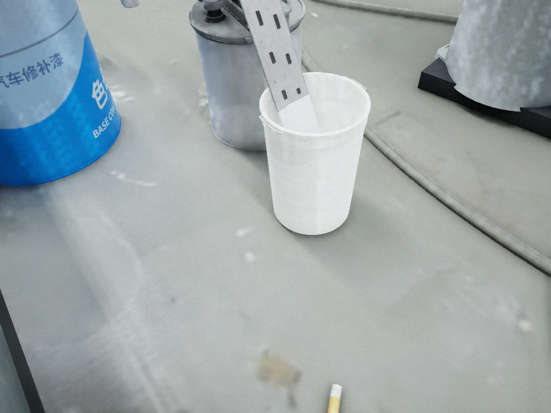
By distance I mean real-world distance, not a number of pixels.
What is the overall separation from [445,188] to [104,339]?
34.5 centimetres

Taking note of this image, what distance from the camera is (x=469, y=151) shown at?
0.47 metres

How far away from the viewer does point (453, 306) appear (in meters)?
0.35

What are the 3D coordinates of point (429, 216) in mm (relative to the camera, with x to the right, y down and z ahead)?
(147, 10, 411)

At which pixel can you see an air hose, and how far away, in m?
(450, 200), 0.412 m

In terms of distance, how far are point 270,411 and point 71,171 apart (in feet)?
1.09

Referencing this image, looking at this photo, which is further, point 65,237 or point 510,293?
point 65,237

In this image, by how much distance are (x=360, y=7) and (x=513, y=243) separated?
50.4cm

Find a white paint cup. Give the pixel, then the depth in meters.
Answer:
(313,204), 0.364 meters

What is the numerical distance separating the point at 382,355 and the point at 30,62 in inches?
15.30

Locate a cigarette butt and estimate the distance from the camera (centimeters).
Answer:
[336, 390], 29.8 centimeters

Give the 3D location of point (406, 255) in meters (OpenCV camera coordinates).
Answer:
(0.116, 0.043, 0.382)

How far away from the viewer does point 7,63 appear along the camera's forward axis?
37.3 centimetres

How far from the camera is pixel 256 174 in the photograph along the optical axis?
46.1cm

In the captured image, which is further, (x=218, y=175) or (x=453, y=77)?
(x=453, y=77)

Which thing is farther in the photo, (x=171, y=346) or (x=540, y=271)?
(x=540, y=271)

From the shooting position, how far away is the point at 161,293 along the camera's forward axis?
1.200ft

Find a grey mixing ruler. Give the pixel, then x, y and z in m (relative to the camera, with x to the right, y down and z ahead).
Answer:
(266,13), at (-0.007, -0.149, 0.332)

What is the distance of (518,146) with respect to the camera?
1.556 ft

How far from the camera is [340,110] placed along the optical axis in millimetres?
375

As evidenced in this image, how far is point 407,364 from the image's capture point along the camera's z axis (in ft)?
1.04
